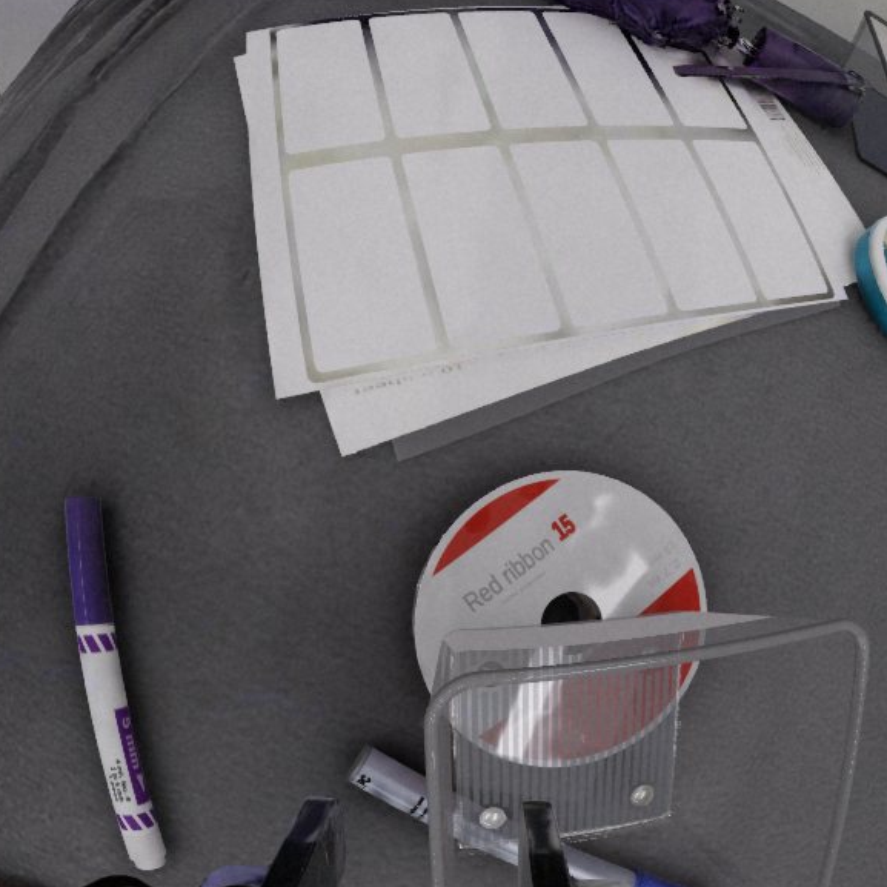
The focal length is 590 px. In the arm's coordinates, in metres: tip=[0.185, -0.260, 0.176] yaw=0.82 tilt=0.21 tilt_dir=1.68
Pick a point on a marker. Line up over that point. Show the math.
Marker: at (383, 783)
Where the gripper would land: (414, 746)
Offset right in the picture: about -0.011 m
Offset up in the picture: about -0.009 m
Picture right, in the arm's axes = (cos(yaw), sin(yaw)) = (cos(0.82), sin(0.82)) = (0.682, 0.731)
Picture up, in the arm's axes = (-sin(yaw), cos(yaw)) = (-0.731, 0.682)
Move = offset right * picture right + offset up * picture up = -0.011 * (0.682, 0.731) + (-0.009) * (-0.731, 0.682) = (-0.001, -0.014) m
Goal = tip + move = (0.185, -0.260) + (-0.001, -0.014) = (0.184, -0.274) m
Length of the move = sqrt((-0.001)^2 + (-0.014)^2) = 0.014 m
Lined up before the move (within 0.02 m)? 0.014 < 0.02, so yes
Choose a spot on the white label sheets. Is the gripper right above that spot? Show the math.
White label sheets: at (403, 208)
Where the gripper would land: (414, 746)
Offset right in the picture: about -0.008 m
Offset up in the picture: about 0.208 m
Picture right, in the arm's axes = (cos(yaw), sin(yaw)) = (cos(0.82), sin(0.82)) = (0.682, 0.731)
Picture up, in the arm's axes = (-sin(yaw), cos(yaw)) = (-0.731, 0.682)
Move = offset right * picture right + offset up * picture up = -0.008 * (0.682, 0.731) + 0.208 * (-0.731, 0.682) = (-0.158, 0.136) m
Goal = tip + move = (0.185, -0.260) + (-0.158, 0.136) = (0.027, -0.124) m
Length of the move = sqrt((-0.158)^2 + 0.136^2) = 0.208 m
Lined up (within 0.02 m)? 0.208 >= 0.02, so no
